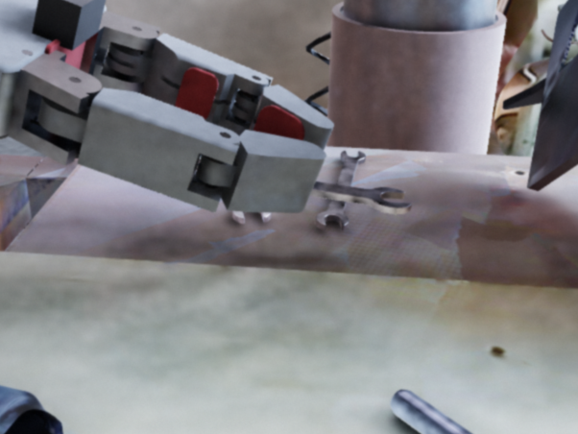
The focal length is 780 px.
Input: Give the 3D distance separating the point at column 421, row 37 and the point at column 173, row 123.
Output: The distance is about 328 millimetres.
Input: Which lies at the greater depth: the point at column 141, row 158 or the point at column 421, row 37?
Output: The point at column 421, row 37 is the farther one.
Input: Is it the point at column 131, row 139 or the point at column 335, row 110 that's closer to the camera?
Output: The point at column 131, row 139.
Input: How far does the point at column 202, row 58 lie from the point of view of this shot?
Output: 464 millimetres, roughly.
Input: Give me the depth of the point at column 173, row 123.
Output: It's 376 millimetres away.
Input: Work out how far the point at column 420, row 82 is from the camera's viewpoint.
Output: Roughly 657 millimetres.
